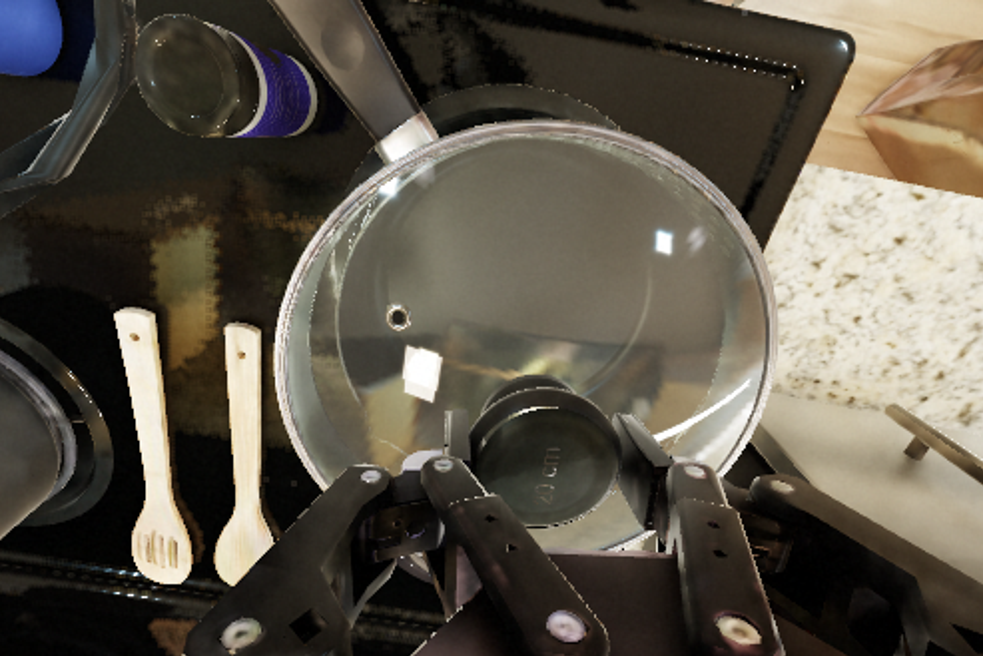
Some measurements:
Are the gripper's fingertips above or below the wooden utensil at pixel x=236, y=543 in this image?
above
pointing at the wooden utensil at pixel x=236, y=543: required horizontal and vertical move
left: 9.5 in, down: 8.8 in
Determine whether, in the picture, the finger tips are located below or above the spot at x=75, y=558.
above
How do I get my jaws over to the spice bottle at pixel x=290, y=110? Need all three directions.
left: 4.7 in, up: 5.1 in, forward: 4.9 in
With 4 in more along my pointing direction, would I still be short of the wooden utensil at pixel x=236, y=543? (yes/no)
yes
